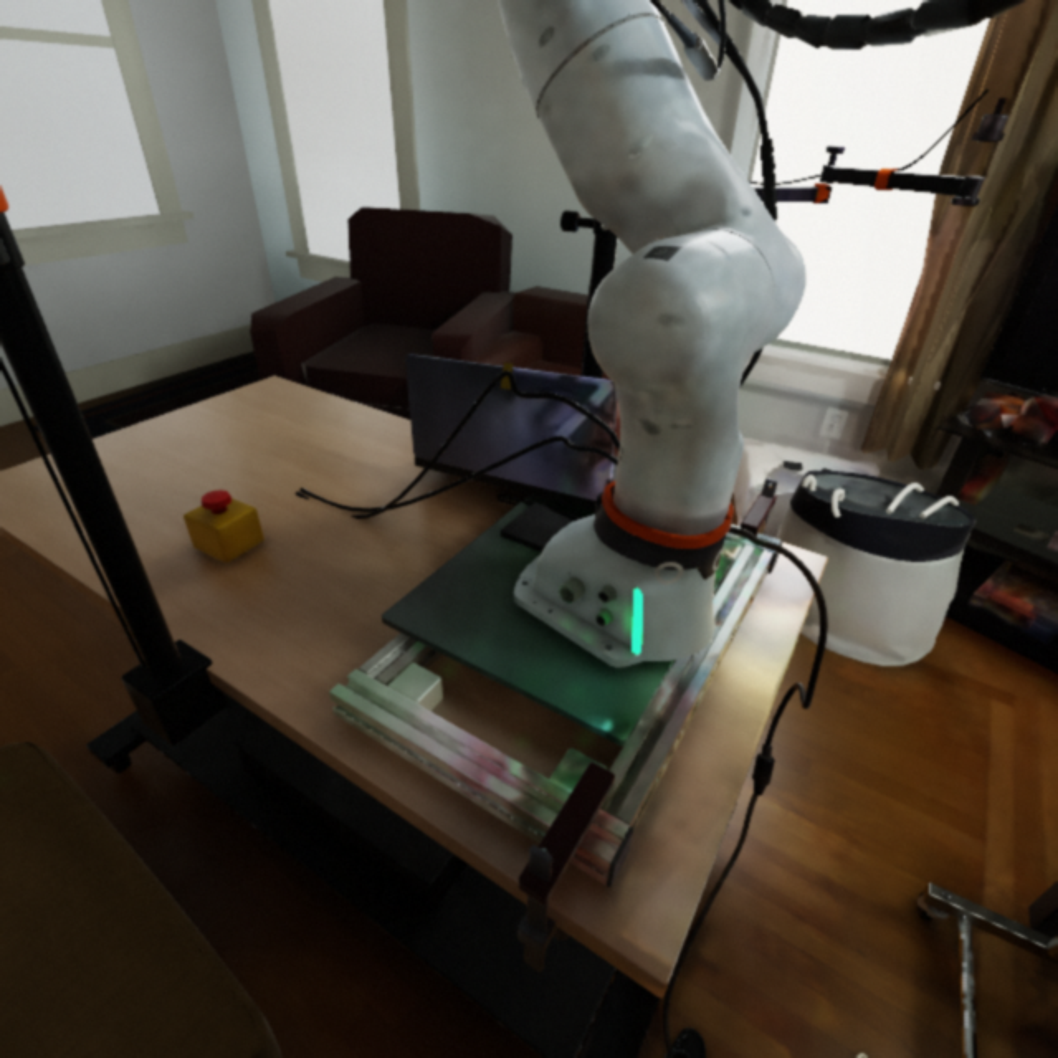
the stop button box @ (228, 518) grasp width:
4 inches.
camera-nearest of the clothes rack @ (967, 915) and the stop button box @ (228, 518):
The stop button box.
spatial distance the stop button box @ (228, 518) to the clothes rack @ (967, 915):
54 inches.
